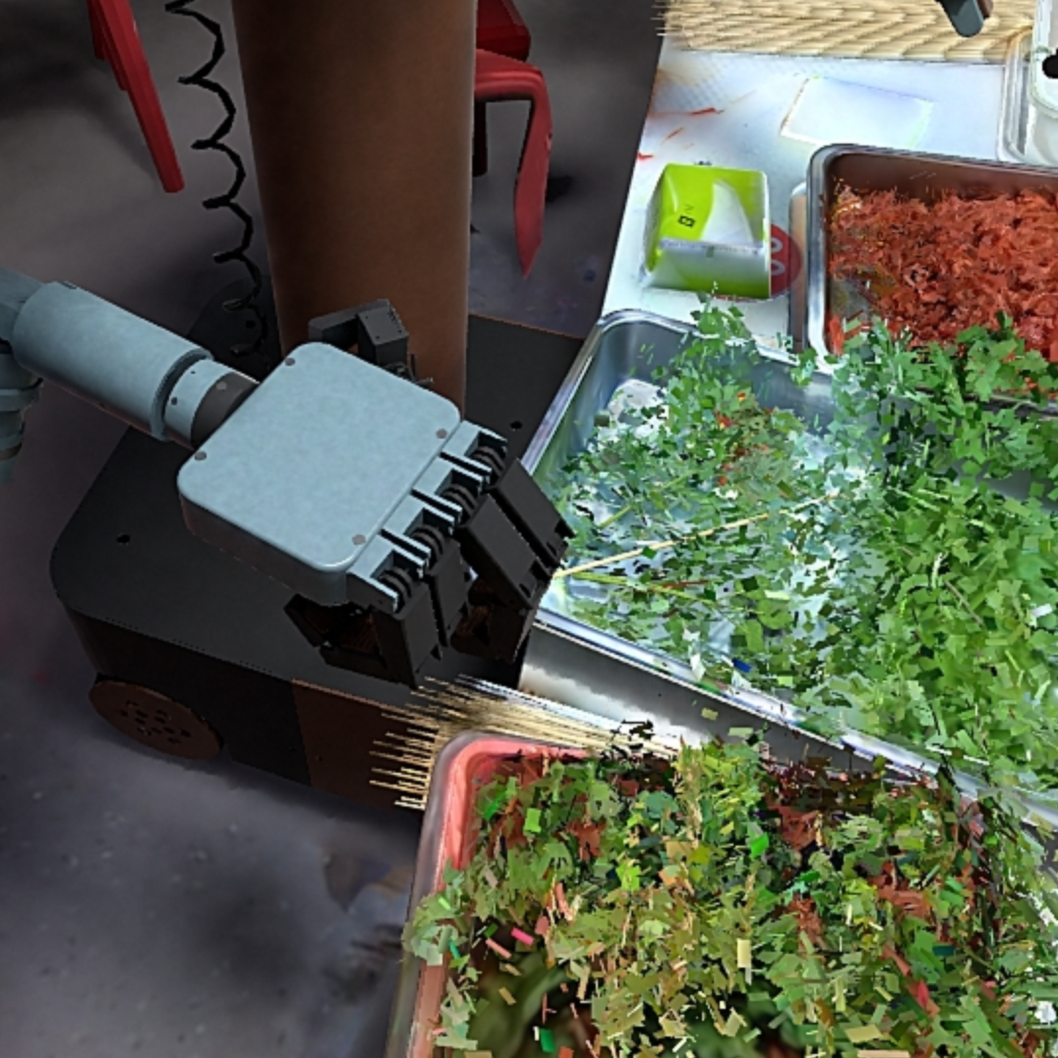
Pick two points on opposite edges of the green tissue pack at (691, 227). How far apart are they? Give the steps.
True span ~ 9.7 cm
Endpoints: (645, 222), (770, 237)
Span in the image = sqrt((770 - 645)**2 + (237 - 222)**2) = 126 px
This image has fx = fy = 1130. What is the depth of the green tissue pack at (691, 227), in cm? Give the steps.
Depth = focal length * true span / span in the image = 1130 * 9.7 / 126 = 87.0 cm
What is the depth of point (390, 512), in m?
0.47
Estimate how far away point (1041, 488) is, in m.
0.65
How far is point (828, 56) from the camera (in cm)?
105.4
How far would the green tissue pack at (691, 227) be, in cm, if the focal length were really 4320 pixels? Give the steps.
Depth = focal length * true span / span in the image = 4320 * 9.7 / 126 = 332.6 cm
